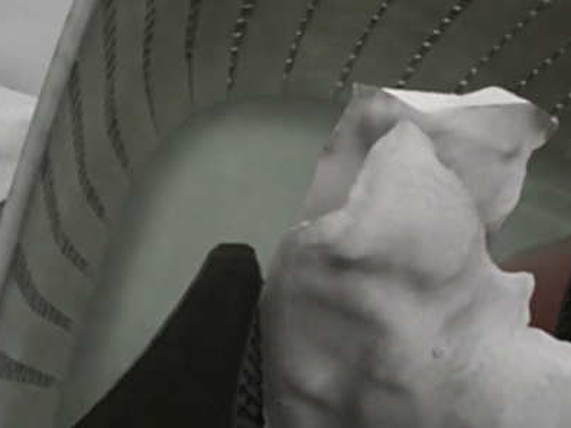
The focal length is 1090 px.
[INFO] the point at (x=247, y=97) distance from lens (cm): 21.4
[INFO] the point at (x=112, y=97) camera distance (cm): 17.1
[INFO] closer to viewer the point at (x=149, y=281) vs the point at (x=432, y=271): point at (x=432, y=271)
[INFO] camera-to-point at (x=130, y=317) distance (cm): 20.7
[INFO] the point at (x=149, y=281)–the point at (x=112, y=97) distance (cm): 4.9
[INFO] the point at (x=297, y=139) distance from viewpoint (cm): 21.9
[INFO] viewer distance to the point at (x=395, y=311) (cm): 9.4
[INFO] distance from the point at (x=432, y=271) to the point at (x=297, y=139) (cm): 13.0
